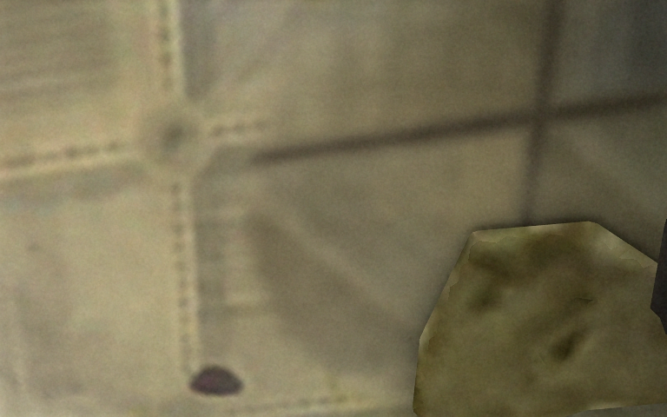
How far away does the point at (547, 349) sit from the point where this was shot?
5.8 inches
camera to the point at (645, 265) distance pls
5.5 inches
I'd like the distance from the camera to the point at (569, 280).
5.5 inches
What is the depth value of the point at (546, 349)?
5.8 inches
Let me know the depth of the point at (447, 334).
5.7 inches
please estimate depth for the point at (418, 364)
6.0 inches
